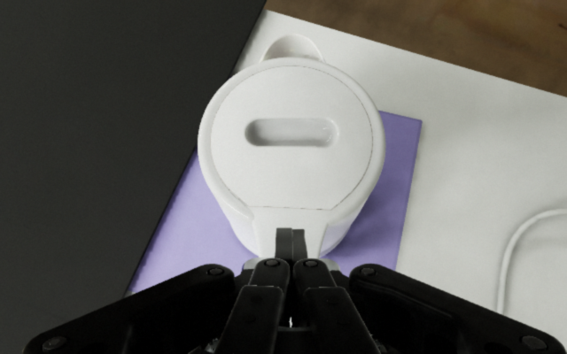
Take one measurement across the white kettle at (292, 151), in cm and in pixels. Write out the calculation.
Real size ≈ 12.5 cm
Edges: (228, 79), (353, 220)
Size in pixels = √((353 - 228)² + (220 - 79)²) = 188 px
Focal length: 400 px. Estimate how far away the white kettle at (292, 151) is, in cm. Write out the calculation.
Distance from the camera = focal length · real size / size in pixels = 400 · 12.5 / 188 = 26.6 cm
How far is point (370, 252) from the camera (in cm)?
40.9
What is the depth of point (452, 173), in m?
0.434
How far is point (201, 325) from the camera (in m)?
0.130
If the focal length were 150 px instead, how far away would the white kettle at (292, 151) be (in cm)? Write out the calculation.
Distance from the camera = focal length · real size / size in pixels = 150 · 12.5 / 188 = 10.0 cm
